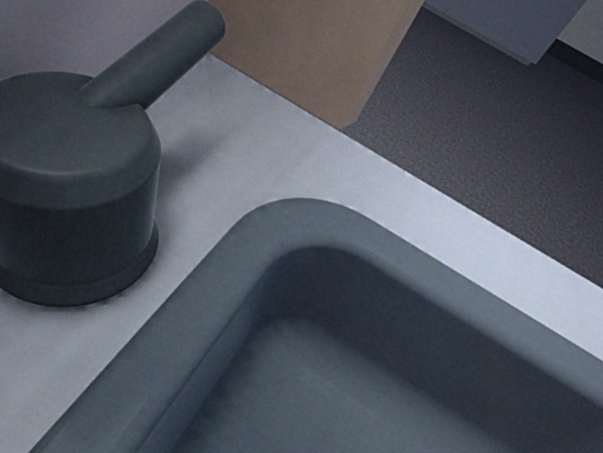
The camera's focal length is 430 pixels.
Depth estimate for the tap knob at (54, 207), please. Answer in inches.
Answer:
3.2 inches
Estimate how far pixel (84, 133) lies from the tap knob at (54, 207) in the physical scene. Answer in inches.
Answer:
0.6 inches
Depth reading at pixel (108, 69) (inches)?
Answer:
3.7 inches
